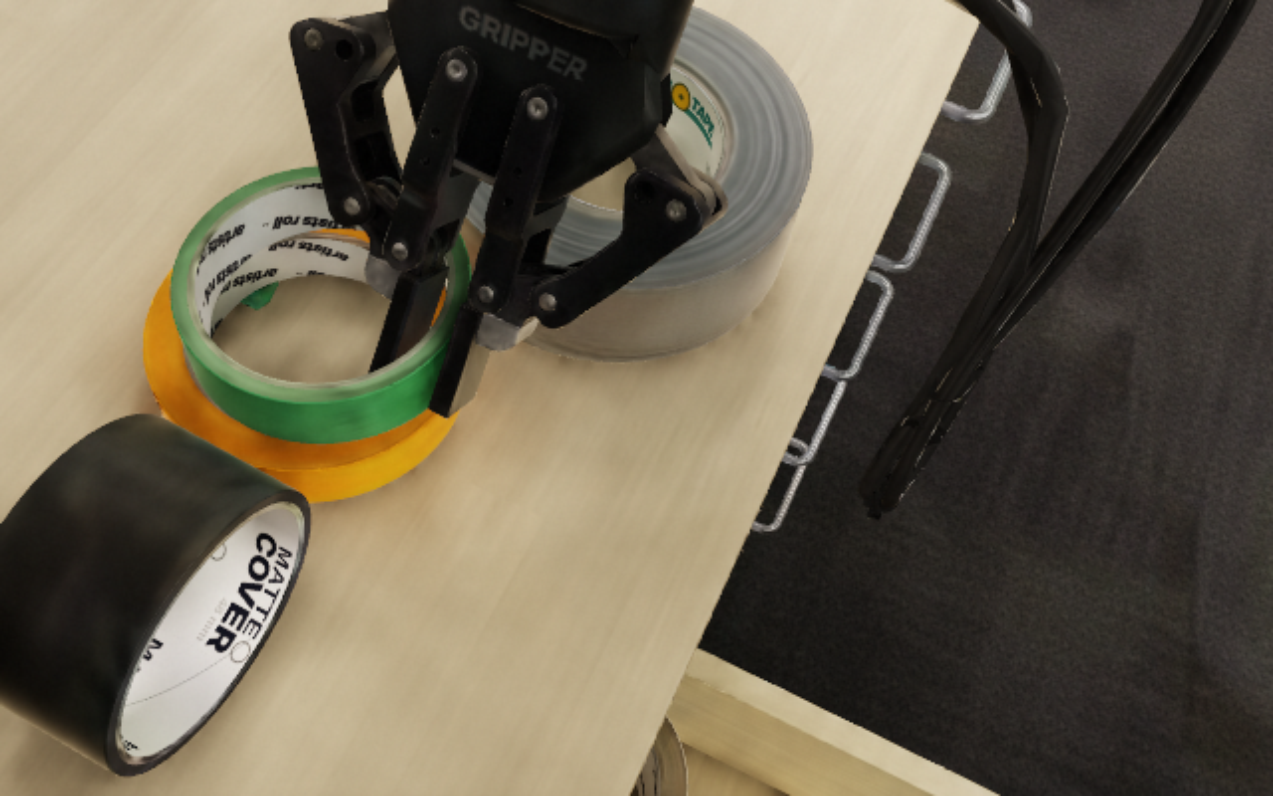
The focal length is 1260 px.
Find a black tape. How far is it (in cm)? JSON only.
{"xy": [156, 546], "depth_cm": 31.4}
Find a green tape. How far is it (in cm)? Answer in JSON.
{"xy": [299, 192], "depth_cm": 40.9}
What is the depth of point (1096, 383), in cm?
155.9
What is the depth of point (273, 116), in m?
0.50
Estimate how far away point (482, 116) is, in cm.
34.7
